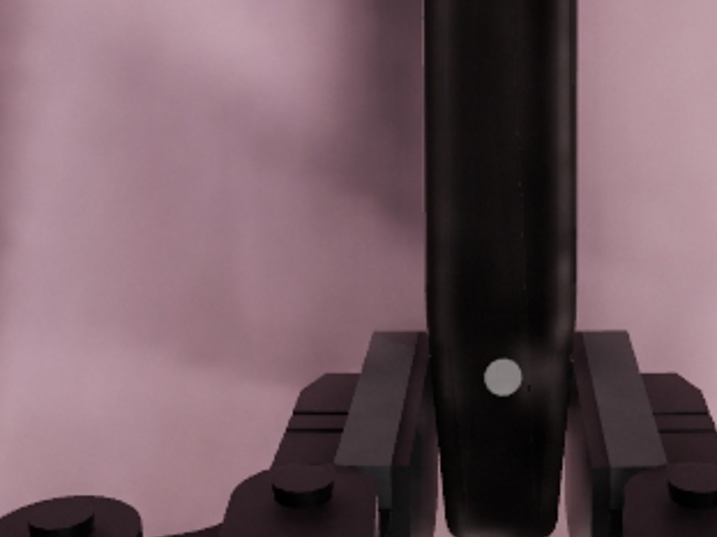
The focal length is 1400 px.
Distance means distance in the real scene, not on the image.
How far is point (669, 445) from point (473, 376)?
0.074 ft

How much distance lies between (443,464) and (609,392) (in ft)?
0.070

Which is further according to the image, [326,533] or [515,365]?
[515,365]

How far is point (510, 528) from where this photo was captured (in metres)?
0.148

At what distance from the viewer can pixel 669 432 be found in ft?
0.449

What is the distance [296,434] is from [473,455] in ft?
0.065

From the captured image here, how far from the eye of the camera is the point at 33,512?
0.368ft

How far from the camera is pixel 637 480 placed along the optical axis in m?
0.116

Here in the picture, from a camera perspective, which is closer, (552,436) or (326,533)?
(326,533)

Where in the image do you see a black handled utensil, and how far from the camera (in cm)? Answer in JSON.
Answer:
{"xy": [487, 298], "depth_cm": 14.5}

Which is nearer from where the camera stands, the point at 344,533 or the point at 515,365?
the point at 344,533

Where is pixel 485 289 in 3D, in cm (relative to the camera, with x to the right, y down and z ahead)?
(1.3, 0.2, 14.5)

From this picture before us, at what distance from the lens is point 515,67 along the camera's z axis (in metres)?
0.142

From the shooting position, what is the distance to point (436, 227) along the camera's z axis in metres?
0.144

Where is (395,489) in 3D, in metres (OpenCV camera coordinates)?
(0.003, 0.019, 0.123)

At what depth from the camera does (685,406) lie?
0.142 metres

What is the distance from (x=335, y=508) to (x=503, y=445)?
3.7 cm

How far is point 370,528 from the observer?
0.362 ft
